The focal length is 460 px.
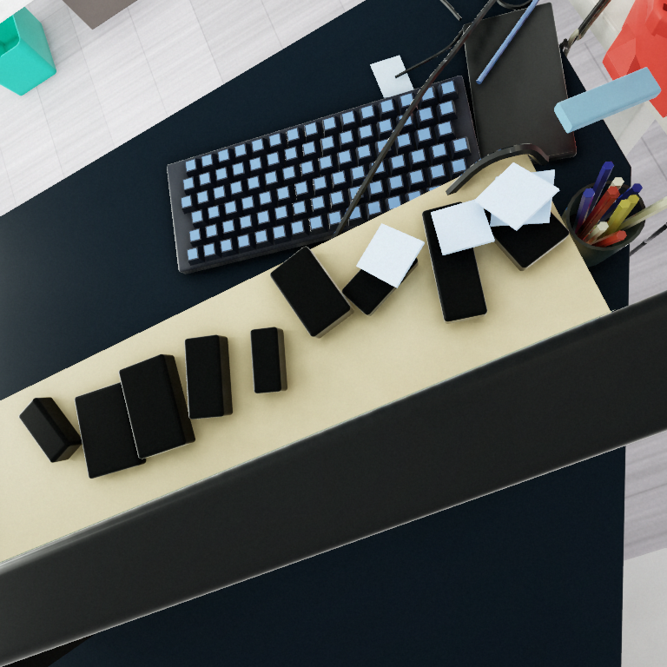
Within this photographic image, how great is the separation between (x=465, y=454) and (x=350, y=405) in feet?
0.836

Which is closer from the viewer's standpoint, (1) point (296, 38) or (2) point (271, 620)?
(2) point (271, 620)

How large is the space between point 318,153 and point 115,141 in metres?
1.257

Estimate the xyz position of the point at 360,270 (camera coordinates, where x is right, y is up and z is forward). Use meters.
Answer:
(0.022, 0.050, 0.361)

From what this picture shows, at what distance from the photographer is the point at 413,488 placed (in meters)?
0.116

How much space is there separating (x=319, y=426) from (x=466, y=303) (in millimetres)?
151

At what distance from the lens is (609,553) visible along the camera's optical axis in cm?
37.1

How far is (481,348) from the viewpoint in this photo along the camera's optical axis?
0.347m

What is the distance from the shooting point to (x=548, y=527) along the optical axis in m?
0.384

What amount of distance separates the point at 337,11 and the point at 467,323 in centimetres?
129.9

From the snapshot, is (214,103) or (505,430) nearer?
(505,430)

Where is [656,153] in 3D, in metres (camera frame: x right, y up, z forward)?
(0.740, 0.413, 1.050)

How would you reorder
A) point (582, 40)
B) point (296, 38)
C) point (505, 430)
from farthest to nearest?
point (296, 38)
point (582, 40)
point (505, 430)

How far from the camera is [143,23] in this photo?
1450mm

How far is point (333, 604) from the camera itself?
0.420 metres

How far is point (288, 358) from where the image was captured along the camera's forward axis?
38.3 centimetres

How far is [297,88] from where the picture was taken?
48.3 centimetres
